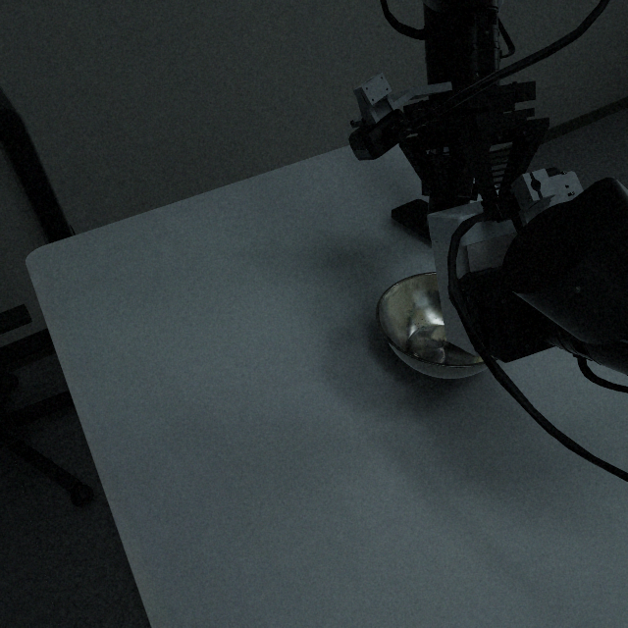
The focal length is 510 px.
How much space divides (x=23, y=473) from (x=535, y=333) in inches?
60.08

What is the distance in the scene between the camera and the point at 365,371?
63.4 centimetres

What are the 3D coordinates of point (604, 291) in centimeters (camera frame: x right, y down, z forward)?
(14.3, -1.1, 25.2)

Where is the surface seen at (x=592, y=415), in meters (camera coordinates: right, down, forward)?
(0.308, 0.112, 0.565)

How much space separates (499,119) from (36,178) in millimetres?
848

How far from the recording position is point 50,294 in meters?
0.79

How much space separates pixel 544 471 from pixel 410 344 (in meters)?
0.22

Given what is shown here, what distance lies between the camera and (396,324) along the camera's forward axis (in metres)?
0.67

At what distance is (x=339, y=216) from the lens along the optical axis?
915mm

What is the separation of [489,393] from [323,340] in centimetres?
21.7

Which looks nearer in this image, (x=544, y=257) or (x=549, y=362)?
(x=544, y=257)

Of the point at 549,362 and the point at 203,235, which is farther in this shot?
the point at 203,235

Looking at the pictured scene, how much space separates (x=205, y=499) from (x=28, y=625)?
3.193 ft

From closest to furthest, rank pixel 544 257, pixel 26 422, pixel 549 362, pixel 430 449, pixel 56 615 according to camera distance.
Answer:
pixel 544 257
pixel 430 449
pixel 549 362
pixel 56 615
pixel 26 422

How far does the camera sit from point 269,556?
0.47 m

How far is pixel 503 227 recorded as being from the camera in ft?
1.41

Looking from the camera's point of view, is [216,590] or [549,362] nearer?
[216,590]

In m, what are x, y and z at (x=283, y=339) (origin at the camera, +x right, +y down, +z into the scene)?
(-0.042, 0.034, 0.686)

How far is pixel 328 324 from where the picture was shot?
0.70 meters

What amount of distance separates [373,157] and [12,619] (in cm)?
133.3

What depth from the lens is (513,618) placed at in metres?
0.42

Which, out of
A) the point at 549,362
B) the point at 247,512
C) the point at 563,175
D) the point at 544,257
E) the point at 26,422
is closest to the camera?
the point at 544,257

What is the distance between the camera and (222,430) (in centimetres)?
58.0
